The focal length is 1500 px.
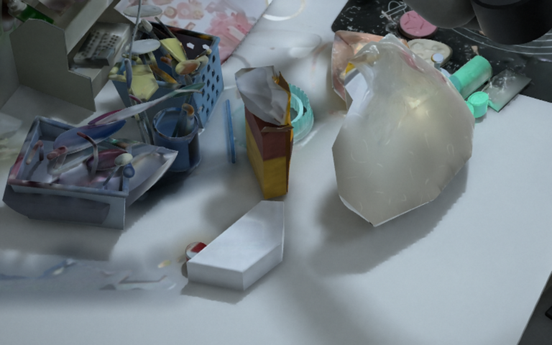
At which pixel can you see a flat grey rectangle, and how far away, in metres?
(505, 93), 2.044 metres

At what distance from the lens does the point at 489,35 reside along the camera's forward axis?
1573 millimetres

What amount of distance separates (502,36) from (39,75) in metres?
0.738

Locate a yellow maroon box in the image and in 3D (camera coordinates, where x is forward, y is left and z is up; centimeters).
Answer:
(261, 105), at (182.5, 1.8, 8.2)

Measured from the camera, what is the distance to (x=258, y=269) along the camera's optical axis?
184.3cm

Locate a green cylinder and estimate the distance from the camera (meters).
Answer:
(466, 78), 2.019 meters

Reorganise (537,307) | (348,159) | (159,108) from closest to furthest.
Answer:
(348,159) → (159,108) → (537,307)

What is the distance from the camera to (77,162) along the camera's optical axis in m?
1.892

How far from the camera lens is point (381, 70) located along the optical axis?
1849 millimetres

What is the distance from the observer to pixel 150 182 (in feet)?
6.284

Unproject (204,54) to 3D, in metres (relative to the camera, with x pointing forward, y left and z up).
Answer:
(1.983, 0.094, 0.155)

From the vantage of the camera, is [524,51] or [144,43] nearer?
[144,43]

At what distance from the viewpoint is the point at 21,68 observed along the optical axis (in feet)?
6.722

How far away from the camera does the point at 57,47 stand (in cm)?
197.3

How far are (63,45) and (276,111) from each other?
0.321m

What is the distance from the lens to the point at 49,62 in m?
2.005

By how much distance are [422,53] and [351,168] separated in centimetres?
32.6

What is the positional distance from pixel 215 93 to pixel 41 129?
0.245 metres

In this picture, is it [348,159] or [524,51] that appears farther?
[524,51]

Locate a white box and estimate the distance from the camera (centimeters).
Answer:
[251,244], 184.5 centimeters

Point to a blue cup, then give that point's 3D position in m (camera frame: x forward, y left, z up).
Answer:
[175, 127], at (1.937, 0.129, 0.058)

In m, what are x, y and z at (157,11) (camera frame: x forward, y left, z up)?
(1.970, 0.155, 0.211)
